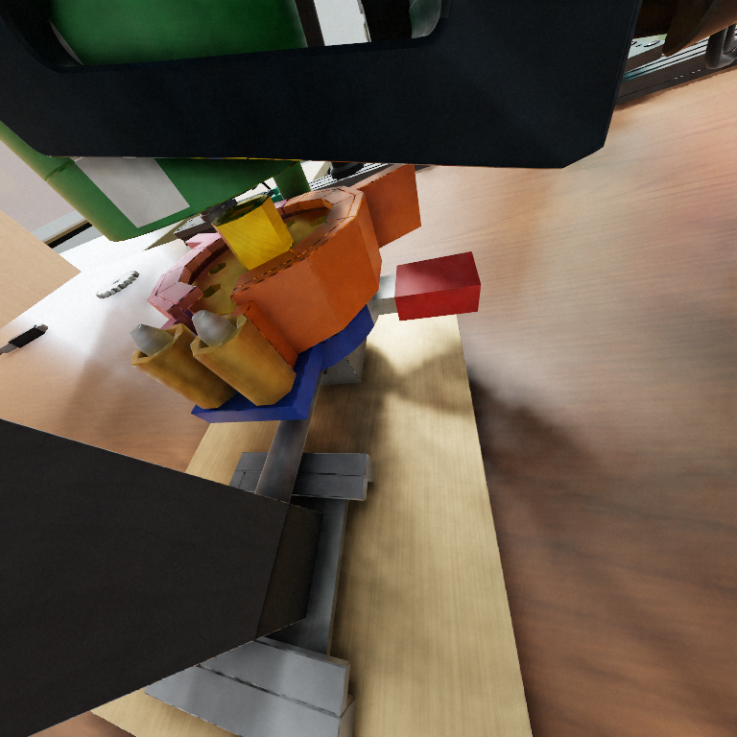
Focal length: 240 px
Work out how far the point at (157, 697) is from the camera's viewpoint. I need it in cm. Round it.
6
What's the camera's distance to the gear at (119, 280), in cm? Round it.
42
distance camera the red block at (416, 281)
I need it in cm. Round it.
9
The point at (587, 539) — depth, in cm? Round it.
7
Could you estimate how much farther the point at (176, 463) is from the camera than the point at (244, 274), in cm? Round it.
8
How far is the red block at (416, 281) away from the gear at (119, 280), in cm? Round it.
58
Would the point at (100, 623) be more than 6cm from the camera in this shot? (yes/no)
No.
Distance of the point at (343, 346) from the lens, in cm? Round it.
9
